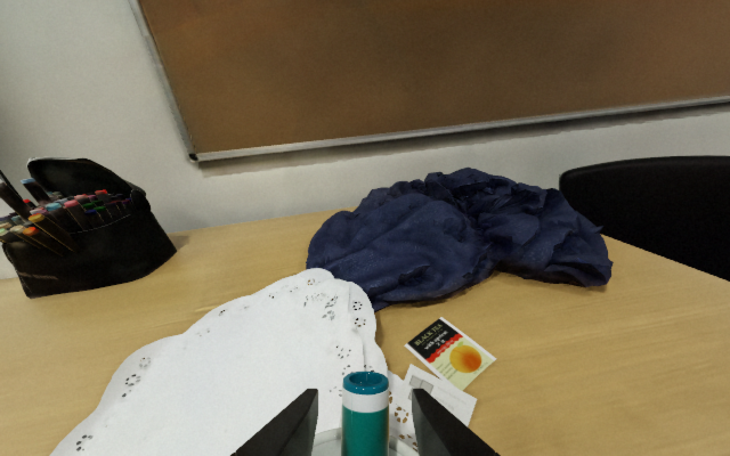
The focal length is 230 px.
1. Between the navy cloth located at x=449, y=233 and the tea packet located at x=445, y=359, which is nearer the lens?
The tea packet
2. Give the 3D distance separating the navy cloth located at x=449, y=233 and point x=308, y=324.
0.231 meters
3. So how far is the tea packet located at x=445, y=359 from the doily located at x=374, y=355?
0.067 meters
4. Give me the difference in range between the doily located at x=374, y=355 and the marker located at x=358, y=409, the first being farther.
0.126 meters
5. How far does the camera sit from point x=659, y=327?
0.228 meters
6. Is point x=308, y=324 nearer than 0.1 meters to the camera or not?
Nope
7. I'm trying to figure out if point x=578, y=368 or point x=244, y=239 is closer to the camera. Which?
Point x=578, y=368
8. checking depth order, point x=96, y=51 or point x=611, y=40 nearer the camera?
Point x=96, y=51
